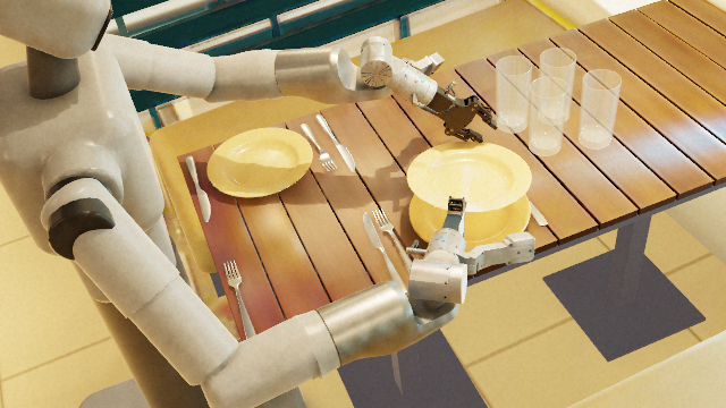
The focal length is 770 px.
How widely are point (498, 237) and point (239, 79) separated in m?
0.558

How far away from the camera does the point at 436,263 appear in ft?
3.646

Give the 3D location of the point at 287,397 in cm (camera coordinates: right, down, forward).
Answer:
(-17.7, 45.3, 180.1)

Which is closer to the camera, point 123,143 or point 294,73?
point 123,143

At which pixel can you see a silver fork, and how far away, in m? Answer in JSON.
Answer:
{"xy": [327, 159], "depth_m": 1.643}

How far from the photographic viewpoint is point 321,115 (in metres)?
1.776

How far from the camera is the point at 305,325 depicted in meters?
1.035

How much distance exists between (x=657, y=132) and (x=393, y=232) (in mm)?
616

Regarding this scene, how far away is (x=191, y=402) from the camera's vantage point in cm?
153.1

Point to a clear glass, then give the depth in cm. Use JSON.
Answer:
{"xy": [545, 99], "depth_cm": 147.8}

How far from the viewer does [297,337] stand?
102.2 centimetres

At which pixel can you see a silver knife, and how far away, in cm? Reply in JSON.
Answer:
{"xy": [373, 234], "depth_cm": 146.6}

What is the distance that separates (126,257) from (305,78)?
1.805ft

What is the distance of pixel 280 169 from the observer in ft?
5.358

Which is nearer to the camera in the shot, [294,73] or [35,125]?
[35,125]

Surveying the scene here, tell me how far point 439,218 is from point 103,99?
0.667 m

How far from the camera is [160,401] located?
1.516 meters

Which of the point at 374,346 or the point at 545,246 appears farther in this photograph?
the point at 545,246

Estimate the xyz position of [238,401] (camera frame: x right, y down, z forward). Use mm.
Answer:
(-161, 257, 1000)

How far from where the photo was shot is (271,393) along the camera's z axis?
102.0cm
